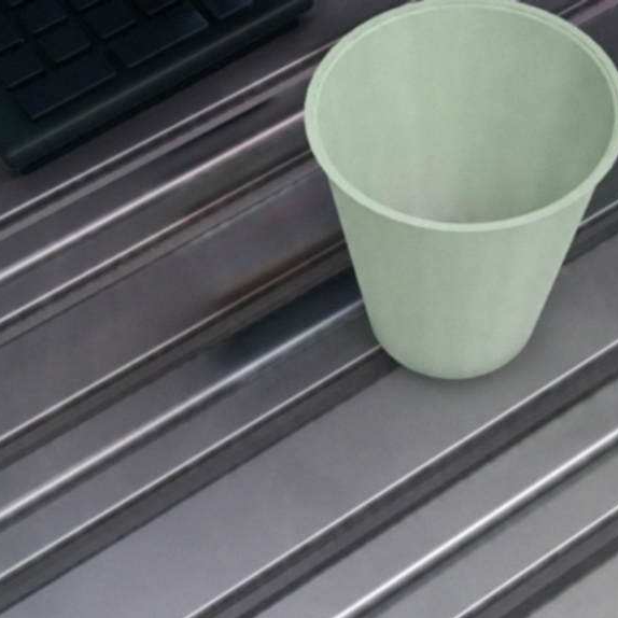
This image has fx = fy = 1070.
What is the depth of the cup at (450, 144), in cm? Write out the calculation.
Real size: about 9.4 cm
Edge pixels: (368, 315), (520, 3)
Apparent size = sqrt((520 - 368)^2 + (315 - 3)^2) = 347 px
Depth = focal length * real size / apparent size = 1070 * 9.4 / 347 = 29.0 cm
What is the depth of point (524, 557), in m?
0.290
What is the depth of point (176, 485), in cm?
32.4
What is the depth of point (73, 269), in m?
0.359
